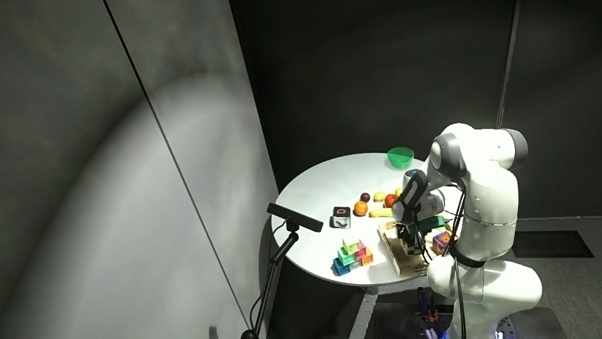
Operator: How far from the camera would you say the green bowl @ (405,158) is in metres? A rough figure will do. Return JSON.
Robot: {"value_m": 2.1}
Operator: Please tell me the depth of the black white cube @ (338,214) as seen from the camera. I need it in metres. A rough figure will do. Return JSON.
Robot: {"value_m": 1.7}
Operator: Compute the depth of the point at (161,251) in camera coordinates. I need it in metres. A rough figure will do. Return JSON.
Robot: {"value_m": 1.1}
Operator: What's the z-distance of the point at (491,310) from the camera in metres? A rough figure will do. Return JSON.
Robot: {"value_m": 0.9}
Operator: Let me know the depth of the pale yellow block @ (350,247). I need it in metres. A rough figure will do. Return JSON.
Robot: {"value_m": 1.4}
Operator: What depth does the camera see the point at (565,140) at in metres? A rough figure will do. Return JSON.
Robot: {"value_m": 2.1}
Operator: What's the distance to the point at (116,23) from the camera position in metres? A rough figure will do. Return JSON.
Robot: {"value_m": 1.0}
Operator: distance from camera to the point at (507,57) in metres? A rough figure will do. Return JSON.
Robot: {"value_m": 1.9}
